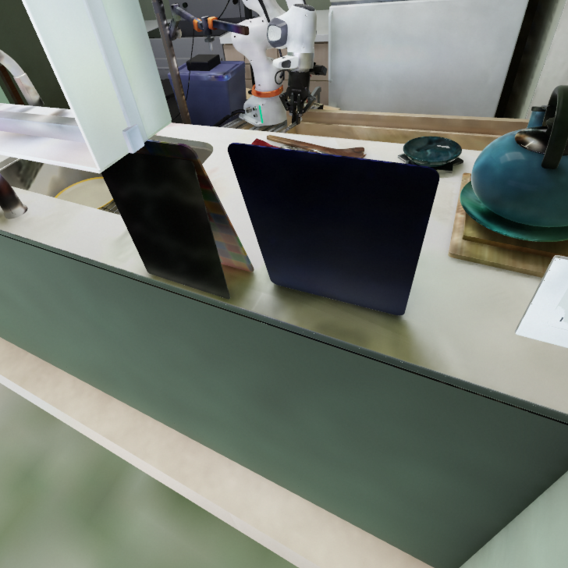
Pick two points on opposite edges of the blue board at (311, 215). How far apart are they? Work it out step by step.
Physical span ≈ 22.9 cm
Opposite edges: (243, 198), (422, 243)
Span in pixels = √((422 - 243)² + (243 - 198)²) = 185 px
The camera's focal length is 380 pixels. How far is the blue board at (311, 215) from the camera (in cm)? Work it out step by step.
Depth = focal length · physical span / span in pixels = 380 · 22.9 / 185 = 47.0 cm
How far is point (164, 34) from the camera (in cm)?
136.9
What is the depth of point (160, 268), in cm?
71.0
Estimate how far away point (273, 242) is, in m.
0.565
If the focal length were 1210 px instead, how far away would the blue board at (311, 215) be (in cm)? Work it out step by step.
Depth = focal length · physical span / span in pixels = 1210 · 22.9 / 185 = 149.8 cm
